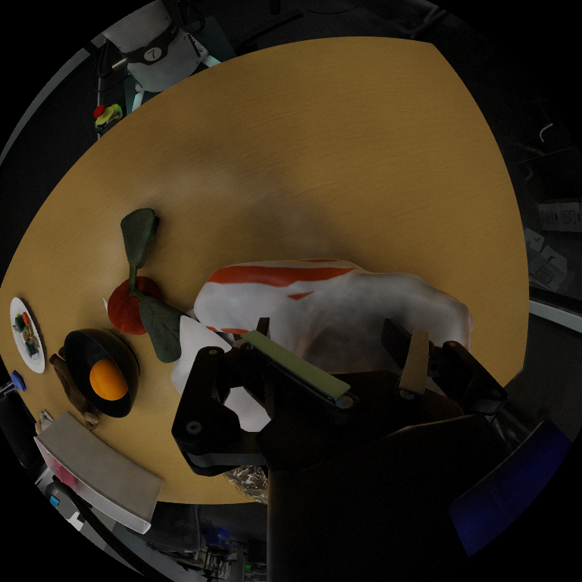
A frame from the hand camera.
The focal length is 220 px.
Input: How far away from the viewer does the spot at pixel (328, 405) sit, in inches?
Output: 2.6
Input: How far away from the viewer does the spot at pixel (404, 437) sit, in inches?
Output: 1.3
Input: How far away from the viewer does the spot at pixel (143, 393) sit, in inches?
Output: 12.7
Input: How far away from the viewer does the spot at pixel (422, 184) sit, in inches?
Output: 10.7
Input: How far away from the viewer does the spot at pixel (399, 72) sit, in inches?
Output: 8.9
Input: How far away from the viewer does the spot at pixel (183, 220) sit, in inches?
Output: 10.7
